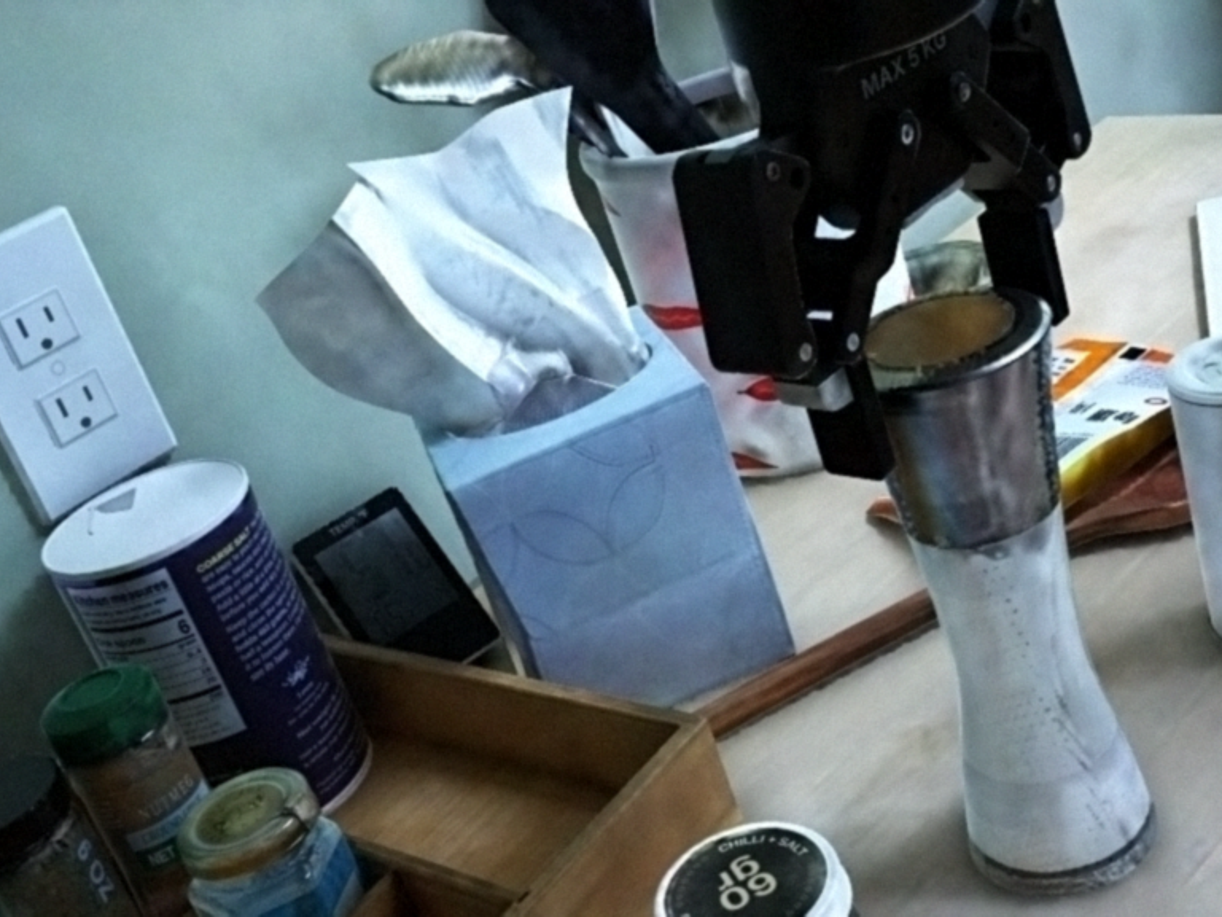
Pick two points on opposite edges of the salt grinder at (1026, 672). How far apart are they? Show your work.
Real size ≈ 19.9 cm
Endpoints: (946, 291), (1073, 894)
Size in pixels = √((1073 − 946)² + (894 − 291)²) = 616 px
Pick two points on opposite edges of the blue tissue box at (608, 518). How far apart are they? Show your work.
Real size ≈ 14.3 cm
Endpoints: (551, 380), (684, 701)
Size in pixels = √((684 − 551)² + (701 − 380)²) = 347 px
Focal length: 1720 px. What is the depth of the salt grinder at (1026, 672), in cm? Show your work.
Depth = focal length × real size / size in pixels = 1720 × 19.9 / 616 = 55.6 cm
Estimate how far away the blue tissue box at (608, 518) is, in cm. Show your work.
Depth = focal length × real size / size in pixels = 1720 × 14.3 / 347 = 70.9 cm
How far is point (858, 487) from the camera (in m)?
0.83
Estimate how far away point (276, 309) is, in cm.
67.2
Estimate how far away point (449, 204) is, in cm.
67.5
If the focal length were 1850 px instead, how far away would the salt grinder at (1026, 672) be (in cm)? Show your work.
Depth = focal length × real size / size in pixels = 1850 × 19.9 / 616 = 59.8 cm
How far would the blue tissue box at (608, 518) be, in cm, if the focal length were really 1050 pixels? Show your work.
Depth = focal length × real size / size in pixels = 1050 × 14.3 / 347 = 43.3 cm
